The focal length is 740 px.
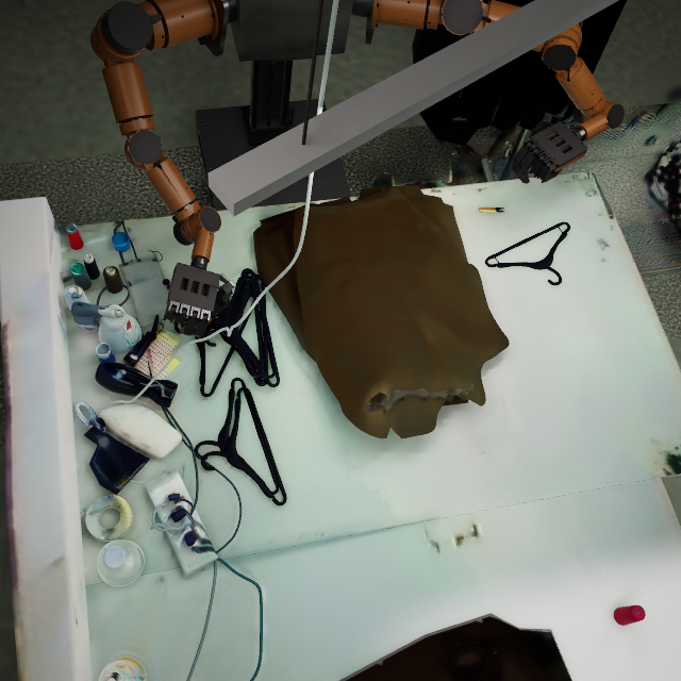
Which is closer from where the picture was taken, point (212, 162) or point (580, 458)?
point (580, 458)

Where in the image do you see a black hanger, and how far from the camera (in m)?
(230, 449), 2.079 m

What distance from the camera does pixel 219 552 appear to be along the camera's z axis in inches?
77.53

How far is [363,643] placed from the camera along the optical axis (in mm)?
1920

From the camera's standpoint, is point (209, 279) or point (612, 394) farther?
point (612, 394)

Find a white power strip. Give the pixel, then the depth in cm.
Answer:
(197,533), 195.2 cm

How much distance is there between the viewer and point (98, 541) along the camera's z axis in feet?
6.375

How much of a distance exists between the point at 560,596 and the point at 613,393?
0.656 meters

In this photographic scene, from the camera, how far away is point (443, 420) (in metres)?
2.209

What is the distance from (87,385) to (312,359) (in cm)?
64.9

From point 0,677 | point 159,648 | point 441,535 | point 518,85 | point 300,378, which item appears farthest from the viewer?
point 518,85

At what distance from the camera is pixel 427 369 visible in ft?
7.012

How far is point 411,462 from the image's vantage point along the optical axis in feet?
7.027

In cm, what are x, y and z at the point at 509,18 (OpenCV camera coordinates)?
(27.4, -52.2, 120.8)

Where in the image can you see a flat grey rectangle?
(148, 291)

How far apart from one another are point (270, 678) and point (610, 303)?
61.34 inches

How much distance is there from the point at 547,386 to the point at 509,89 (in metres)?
1.262

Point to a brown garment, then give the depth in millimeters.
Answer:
(408, 285), 2270 millimeters

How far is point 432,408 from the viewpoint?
211.2 centimetres

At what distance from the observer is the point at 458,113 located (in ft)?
9.695

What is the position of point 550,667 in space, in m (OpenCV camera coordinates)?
(0.543, 0.845, 1.923)
